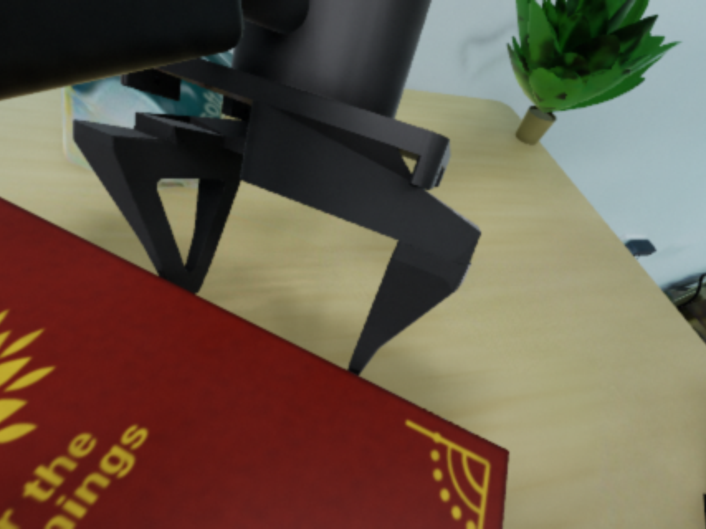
Query: How far does the green leafy plant at x=548, y=61 sit from the spot at pixel x=0, y=68? Reply in plain English.
Result: approx 39.6 cm
Query: Quick one: depth of the green leafy plant at x=548, y=61? Reply in plain English.
Result: Looks like 28.7 cm.
Query: From where this photo was taken, how far away is the spot at pixel x=166, y=334? Reply in plain English.
Result: Looks like 11.4 cm.
Query: Distance of the spot at pixel x=146, y=457 from the lens? Reply in plain English.
Result: Looks like 9.2 cm.
Query: How far off is the spot at pixel x=15, y=481 from whoever took this picture? Reply in plain English.
Result: 8.6 cm, roughly.
Query: What's nearer the camera in this picture, the spot at pixel x=0, y=68 or the spot at pixel x=357, y=176? Reply in plain English.
Result: That would be the spot at pixel x=0, y=68.
Query: Distance between the spot at pixel x=146, y=457 and the spot at pixel x=450, y=516 please
Reply in plain English.
Result: I'd say 9.5 cm.
Query: The spot at pixel x=450, y=516 is less than 20 cm from camera, true?
Result: yes
